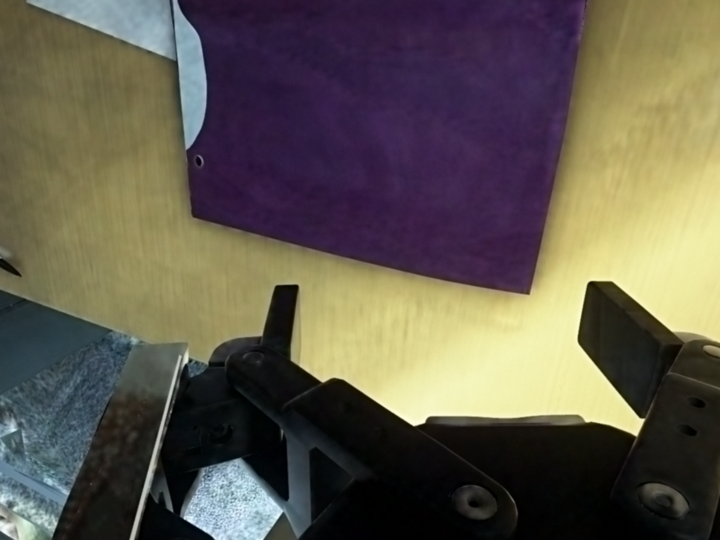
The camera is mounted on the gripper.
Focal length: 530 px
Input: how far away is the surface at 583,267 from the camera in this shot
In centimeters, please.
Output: 28.0 centimeters
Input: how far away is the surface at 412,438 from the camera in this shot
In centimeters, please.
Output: 8.5 centimeters
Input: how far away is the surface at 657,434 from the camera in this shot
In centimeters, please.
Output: 8.6 centimeters
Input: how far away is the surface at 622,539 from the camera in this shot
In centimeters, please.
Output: 7.4 centimeters
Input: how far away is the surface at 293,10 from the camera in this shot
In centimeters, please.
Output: 27.4 centimeters
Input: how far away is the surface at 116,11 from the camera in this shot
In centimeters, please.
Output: 33.8 centimeters
